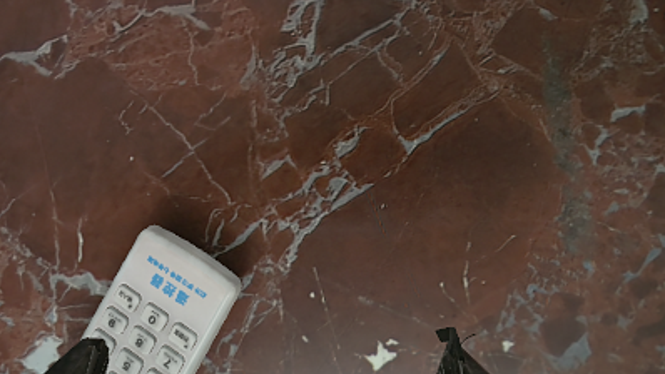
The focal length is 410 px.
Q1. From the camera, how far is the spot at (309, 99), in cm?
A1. 18.9 centimeters

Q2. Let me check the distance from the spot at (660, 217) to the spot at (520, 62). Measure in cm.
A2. 8.4 centimeters

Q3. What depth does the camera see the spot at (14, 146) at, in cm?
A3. 19.3 centimeters

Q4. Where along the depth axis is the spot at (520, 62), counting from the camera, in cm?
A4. 18.6 centimeters

